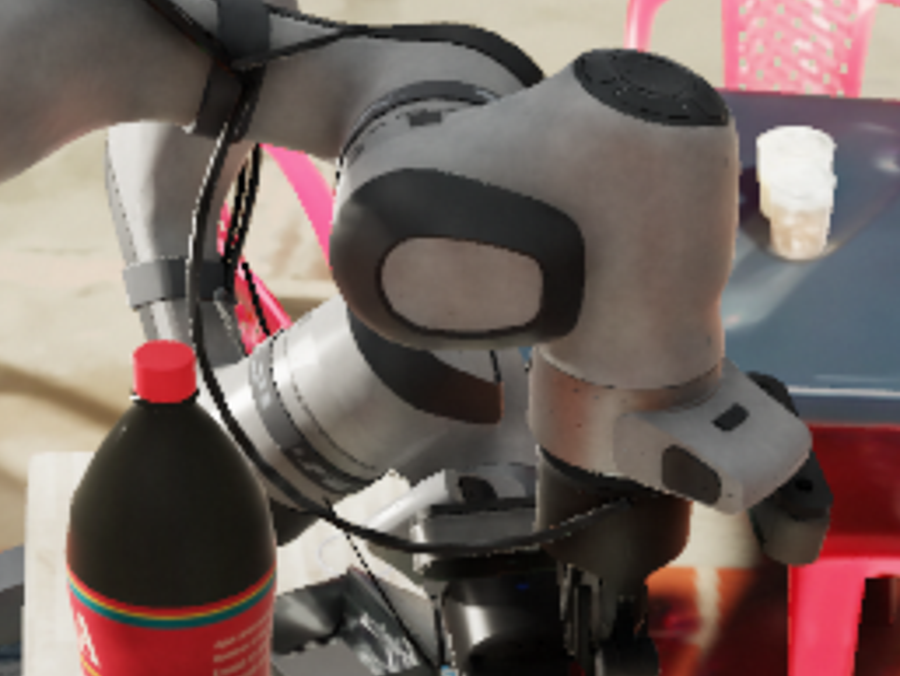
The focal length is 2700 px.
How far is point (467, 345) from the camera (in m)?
1.185
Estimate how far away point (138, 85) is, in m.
1.220
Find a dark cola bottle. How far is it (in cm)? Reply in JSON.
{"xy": [176, 583], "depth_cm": 133.0}
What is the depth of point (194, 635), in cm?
134.9
